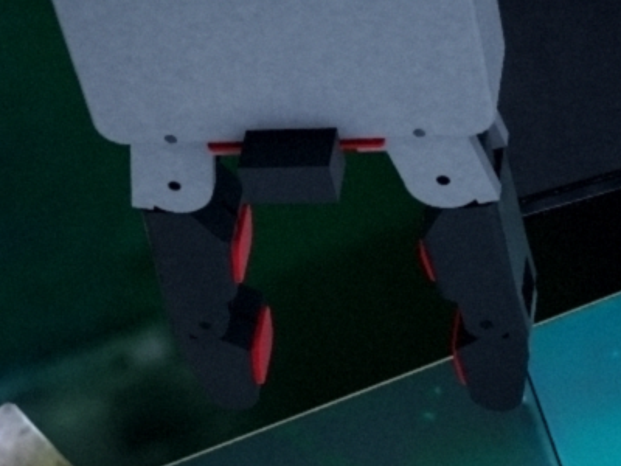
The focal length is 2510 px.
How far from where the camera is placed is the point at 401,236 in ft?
7.259

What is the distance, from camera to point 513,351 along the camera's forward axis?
1164mm

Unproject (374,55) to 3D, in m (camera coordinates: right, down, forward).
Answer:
(0.026, -0.073, 1.032)

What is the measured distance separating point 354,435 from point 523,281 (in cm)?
30.9

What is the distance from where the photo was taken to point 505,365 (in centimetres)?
117.3

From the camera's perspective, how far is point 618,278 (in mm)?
2209

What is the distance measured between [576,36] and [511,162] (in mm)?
103

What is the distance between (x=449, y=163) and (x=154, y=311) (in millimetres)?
1148

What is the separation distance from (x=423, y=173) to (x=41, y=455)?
431mm

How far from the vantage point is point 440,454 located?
4.783 ft

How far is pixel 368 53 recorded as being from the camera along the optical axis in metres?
1.032

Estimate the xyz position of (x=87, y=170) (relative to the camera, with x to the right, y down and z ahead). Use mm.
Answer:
(-198, -56, 2219)

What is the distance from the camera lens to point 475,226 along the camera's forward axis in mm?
1103

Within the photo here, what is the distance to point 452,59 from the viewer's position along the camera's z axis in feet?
3.373

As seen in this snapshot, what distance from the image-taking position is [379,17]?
1.017 m

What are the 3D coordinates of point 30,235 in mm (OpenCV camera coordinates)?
(-248, 2, 2211)
